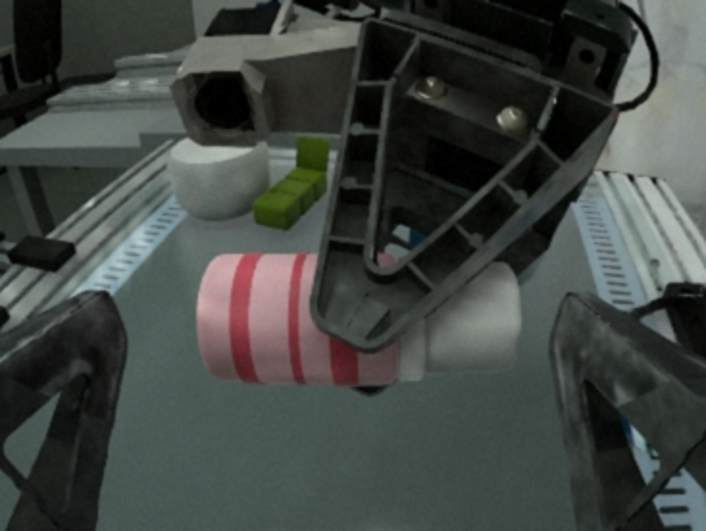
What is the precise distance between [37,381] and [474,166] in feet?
0.444

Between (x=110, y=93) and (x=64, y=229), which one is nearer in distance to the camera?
(x=64, y=229)

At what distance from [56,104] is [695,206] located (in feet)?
3.486

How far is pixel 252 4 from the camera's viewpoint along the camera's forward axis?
127.1cm

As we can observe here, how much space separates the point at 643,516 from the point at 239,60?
0.539 feet

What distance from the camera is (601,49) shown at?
4.08 inches

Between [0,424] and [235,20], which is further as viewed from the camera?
[235,20]

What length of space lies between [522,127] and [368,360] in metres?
0.065

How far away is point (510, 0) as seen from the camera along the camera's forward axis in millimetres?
113

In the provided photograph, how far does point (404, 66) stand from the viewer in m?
0.112

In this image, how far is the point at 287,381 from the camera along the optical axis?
112 mm

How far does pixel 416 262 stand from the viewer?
10.3 cm

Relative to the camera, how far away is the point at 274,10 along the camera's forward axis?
0.547 feet

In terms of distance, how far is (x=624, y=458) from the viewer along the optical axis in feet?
0.259

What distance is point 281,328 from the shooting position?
103 millimetres

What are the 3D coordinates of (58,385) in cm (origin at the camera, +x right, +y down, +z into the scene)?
(-5.3, 2.2, 7.6)

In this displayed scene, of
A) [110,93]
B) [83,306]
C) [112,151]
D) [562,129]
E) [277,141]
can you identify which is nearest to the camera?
[83,306]

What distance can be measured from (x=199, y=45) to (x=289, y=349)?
0.114m

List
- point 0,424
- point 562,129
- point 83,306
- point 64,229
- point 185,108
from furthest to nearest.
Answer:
point 64,229
point 185,108
point 562,129
point 83,306
point 0,424

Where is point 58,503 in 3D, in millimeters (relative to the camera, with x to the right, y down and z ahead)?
(-57, 47, 76)

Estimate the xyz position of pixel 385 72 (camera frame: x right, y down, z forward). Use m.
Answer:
(0.009, -0.054, 0.129)

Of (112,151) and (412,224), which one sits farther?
(112,151)

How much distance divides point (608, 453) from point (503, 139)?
7.4cm
